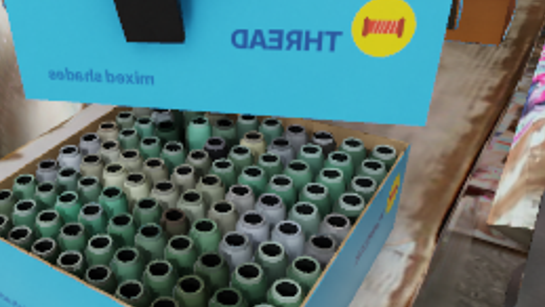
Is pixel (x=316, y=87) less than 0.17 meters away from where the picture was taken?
no
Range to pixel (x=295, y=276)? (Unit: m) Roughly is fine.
0.25 meters
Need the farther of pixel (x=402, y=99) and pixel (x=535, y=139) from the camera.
pixel (x=535, y=139)
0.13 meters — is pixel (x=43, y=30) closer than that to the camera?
no
